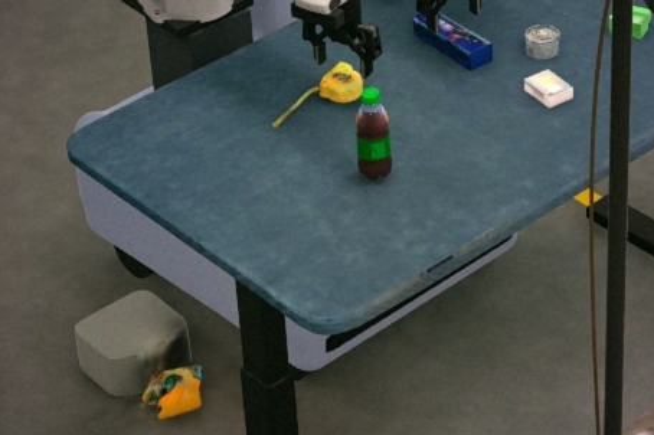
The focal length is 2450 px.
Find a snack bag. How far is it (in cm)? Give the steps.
Position in the image: (173, 386)
Edge pixels: (144, 400), (198, 385)
Span in pixels = sqrt((198 - 144)^2 + (400 - 385)^2) = 56 px
True span: about 10.9 cm
Depth = focal length * true span / span in pixels = 2450 * 10.9 / 56 = 476.9 cm
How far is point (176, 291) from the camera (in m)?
5.076
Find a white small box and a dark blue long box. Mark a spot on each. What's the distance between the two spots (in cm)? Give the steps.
White small box: pixel (548, 94), depth: about 418.6 cm
Dark blue long box: pixel (460, 49), depth: about 429.7 cm
Offset across the image: about 16.9 cm
Depth offset = 429.7 - 418.6 = 11.1 cm
Straight-line distance = sqrt(offset across the image^2 + depth offset^2) = sqrt(16.9^2 + 11.1^2) = 20.2 cm
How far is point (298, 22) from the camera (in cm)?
445.6
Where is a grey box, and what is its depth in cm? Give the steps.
Position in the image: (150, 347)
Edge pixels: (83, 371), (182, 317)
Span in pixels = sqrt((182 - 83)^2 + (371 - 317)^2) = 113 px
True span: about 22.6 cm
Depth = focal length * true span / span in pixels = 2450 * 22.6 / 113 = 490.0 cm
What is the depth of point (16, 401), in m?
4.817
